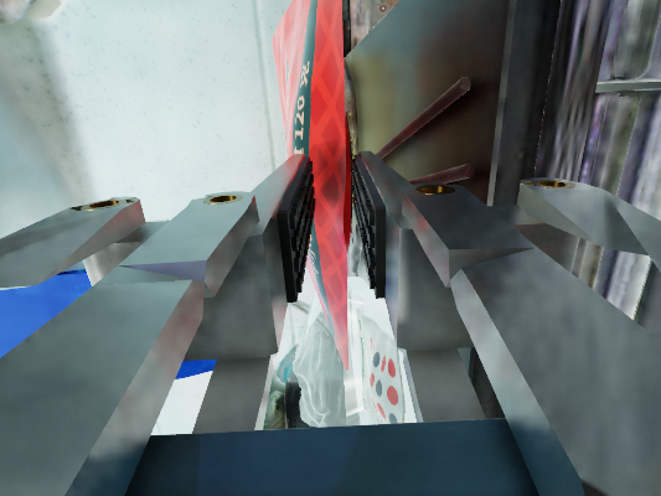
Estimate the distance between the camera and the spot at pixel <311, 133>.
14.1 cm
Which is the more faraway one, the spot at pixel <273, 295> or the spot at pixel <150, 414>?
the spot at pixel <273, 295>
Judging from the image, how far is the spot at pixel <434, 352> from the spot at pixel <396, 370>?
19.0 cm
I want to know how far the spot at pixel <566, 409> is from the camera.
1.6 cm
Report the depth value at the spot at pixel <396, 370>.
23.7 cm
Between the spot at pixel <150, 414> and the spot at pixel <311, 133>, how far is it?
13.2 cm
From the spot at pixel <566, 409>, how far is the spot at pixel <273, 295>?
4.8 cm
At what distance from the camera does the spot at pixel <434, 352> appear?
6.0 cm
